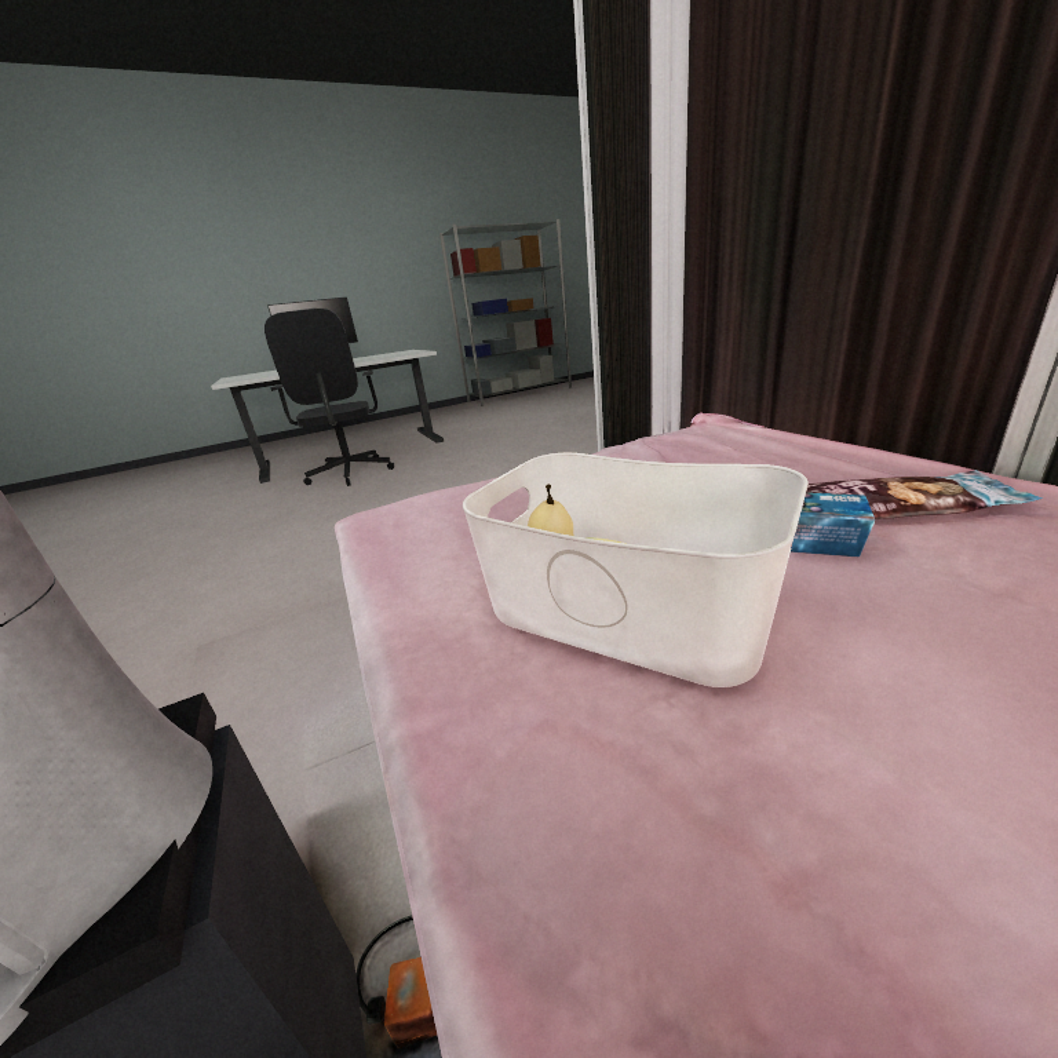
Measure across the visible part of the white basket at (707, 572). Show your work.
True span ≈ 24.1 cm
Opposite edges: (463, 503), (780, 585)
Span in the image = √((780 - 463)² + (585 - 503)²) = 327 px
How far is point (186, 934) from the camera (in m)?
0.23
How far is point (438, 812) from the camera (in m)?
0.26
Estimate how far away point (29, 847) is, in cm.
19.4
